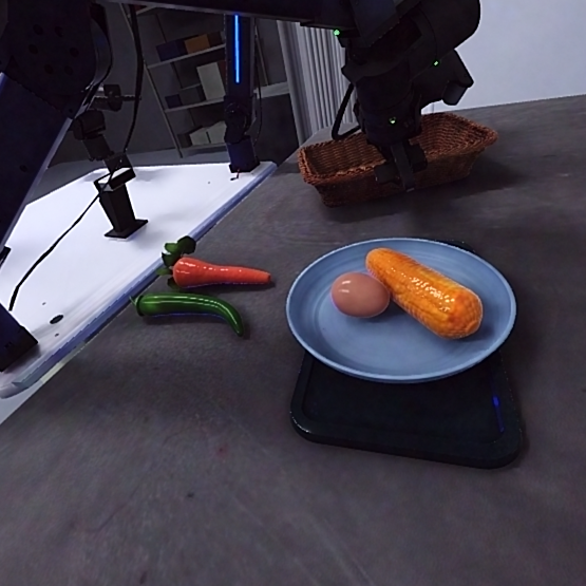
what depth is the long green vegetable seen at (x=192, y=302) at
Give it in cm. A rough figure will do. Roughly 40 cm.
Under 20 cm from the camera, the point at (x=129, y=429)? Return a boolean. false
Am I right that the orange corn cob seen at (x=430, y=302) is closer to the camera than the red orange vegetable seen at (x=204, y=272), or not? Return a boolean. true
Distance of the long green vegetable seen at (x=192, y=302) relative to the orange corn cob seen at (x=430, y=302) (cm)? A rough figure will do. Close to 26 cm.
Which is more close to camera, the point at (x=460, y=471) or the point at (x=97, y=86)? The point at (x=460, y=471) is closer to the camera.
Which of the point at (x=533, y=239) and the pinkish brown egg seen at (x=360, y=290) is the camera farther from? I think the point at (x=533, y=239).
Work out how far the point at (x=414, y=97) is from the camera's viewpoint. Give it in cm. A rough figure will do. The point at (x=414, y=97) sits about 37 cm away.
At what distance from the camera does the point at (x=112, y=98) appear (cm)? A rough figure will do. Close to 82 cm.
